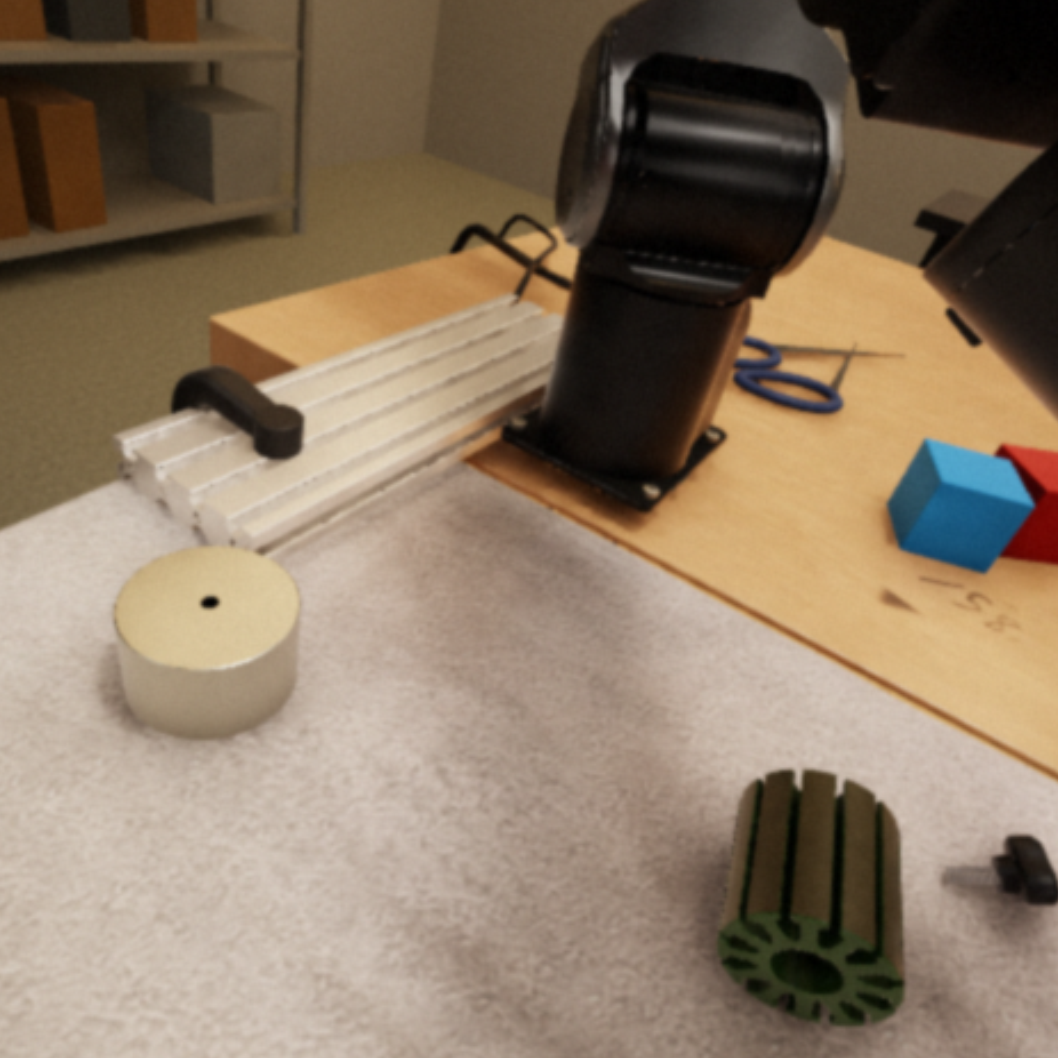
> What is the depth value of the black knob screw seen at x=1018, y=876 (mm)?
221 mm
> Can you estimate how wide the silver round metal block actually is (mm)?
48 mm
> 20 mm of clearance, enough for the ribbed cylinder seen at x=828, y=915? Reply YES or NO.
NO
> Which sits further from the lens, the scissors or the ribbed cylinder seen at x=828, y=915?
the scissors
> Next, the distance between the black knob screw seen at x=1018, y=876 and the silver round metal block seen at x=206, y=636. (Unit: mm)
233 mm
